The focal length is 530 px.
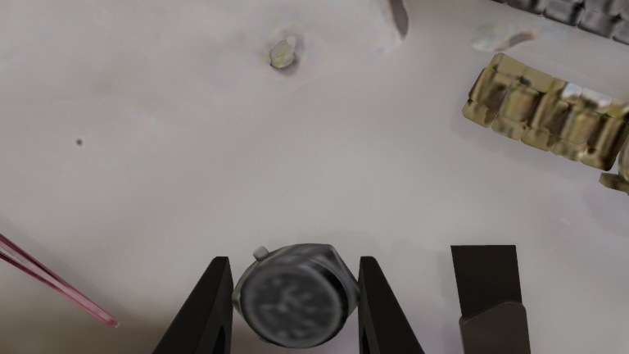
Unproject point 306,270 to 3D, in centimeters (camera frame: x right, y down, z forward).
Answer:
(-0.2, 2.1, 11.7)

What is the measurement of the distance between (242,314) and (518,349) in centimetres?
7.8

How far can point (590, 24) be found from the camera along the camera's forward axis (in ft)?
0.367

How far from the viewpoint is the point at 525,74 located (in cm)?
11.9

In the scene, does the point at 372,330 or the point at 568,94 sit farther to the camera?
the point at 568,94

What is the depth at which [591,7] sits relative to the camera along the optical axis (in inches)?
4.36

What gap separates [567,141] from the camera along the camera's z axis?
0.125 metres

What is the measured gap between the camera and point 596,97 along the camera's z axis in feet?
0.395

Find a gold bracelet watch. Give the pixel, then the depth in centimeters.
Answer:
(543, 116), 12.2 centimeters

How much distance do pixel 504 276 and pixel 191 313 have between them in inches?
3.29

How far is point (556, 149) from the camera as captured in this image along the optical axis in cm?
12.5

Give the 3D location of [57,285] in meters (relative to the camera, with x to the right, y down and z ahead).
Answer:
(-0.068, 0.029, 0.138)

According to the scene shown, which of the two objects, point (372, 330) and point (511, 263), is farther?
point (511, 263)

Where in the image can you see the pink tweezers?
(93, 310)

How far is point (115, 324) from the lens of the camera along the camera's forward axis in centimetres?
14.4

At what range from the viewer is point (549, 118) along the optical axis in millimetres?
122

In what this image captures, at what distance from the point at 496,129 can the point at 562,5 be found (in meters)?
0.029

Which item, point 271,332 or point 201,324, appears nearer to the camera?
point 201,324

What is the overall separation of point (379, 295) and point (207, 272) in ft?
0.122
